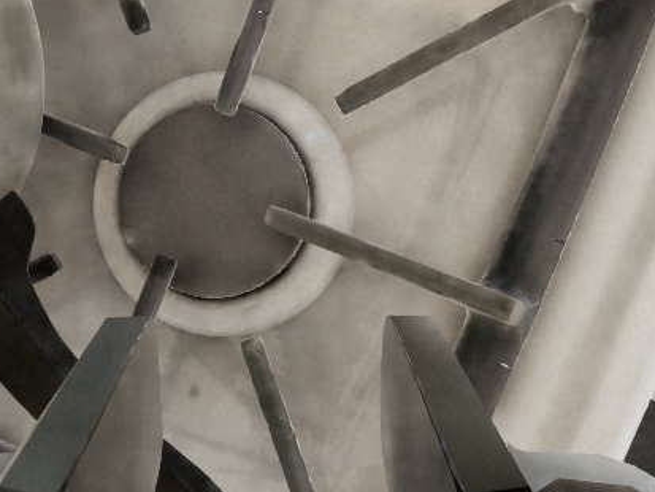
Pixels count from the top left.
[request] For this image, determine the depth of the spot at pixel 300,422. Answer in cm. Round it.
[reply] Around 26 cm.
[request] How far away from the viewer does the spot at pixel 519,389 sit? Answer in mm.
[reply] It's about 232 mm away.
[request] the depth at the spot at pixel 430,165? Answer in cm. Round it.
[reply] About 26 cm from the camera.
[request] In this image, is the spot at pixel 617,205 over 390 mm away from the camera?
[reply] no
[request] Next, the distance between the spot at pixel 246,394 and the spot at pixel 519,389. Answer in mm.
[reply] The distance is about 103 mm.
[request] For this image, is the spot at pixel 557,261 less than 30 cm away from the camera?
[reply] yes
